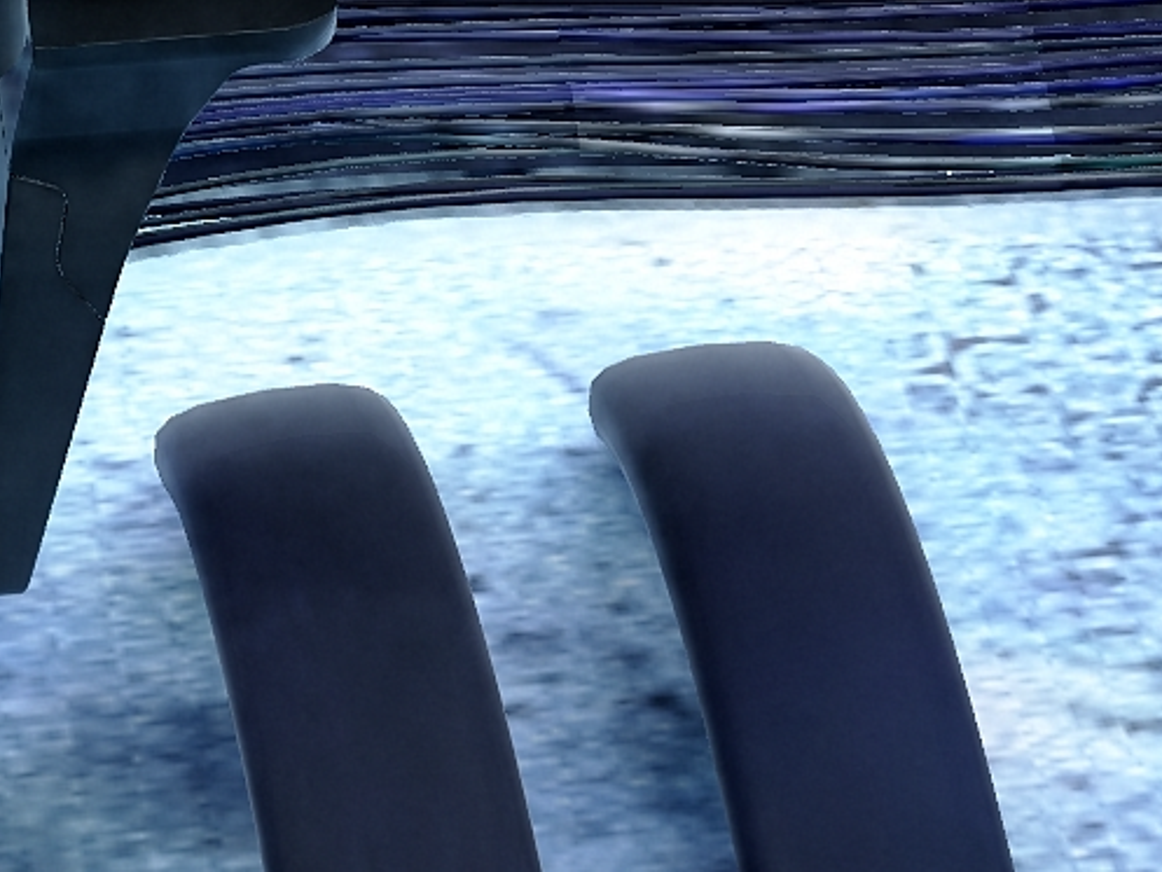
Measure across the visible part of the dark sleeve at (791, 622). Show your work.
Actual size ≈ 2.6 cm
Edge pixels: (687, 657), (932, 577)
Apparent size = √((932 - 687)² + (657 - 577)²) = 258 px
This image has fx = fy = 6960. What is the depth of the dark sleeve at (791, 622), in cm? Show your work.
Depth = focal length · actual size / apparent size = 6960 · 2.6 / 258 = 70.1 cm
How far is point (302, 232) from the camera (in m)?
0.778
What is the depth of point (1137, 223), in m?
0.780
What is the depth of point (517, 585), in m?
0.720
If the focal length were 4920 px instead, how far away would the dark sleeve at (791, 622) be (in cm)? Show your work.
Depth = focal length · actual size / apparent size = 4920 · 2.6 / 258 = 49.6 cm
